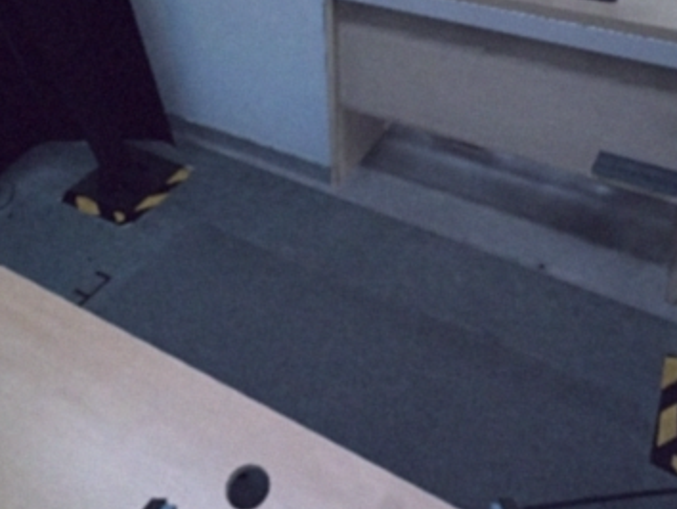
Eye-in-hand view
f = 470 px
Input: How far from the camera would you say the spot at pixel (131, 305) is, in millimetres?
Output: 1420 mm
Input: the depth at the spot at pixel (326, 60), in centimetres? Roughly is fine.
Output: 143 cm
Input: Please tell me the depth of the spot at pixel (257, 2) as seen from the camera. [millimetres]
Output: 1409 mm
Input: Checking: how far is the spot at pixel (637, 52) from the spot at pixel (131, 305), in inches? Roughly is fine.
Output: 57 in
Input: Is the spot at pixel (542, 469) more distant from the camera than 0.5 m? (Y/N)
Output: Y
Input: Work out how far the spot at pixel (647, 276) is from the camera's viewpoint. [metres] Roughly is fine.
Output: 1.44 m
